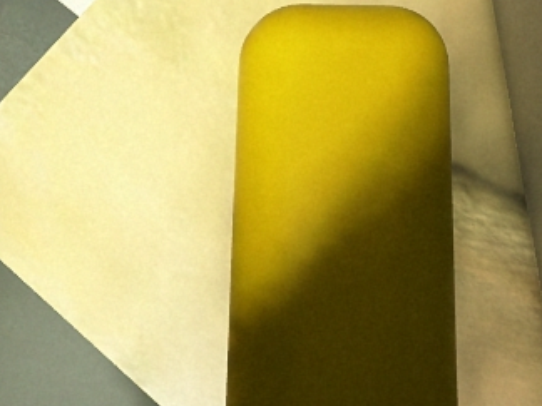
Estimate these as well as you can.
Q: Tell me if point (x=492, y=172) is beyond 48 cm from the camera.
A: no
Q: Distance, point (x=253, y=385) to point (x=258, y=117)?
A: 6.4 cm
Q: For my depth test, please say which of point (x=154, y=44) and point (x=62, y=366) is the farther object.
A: point (x=62, y=366)
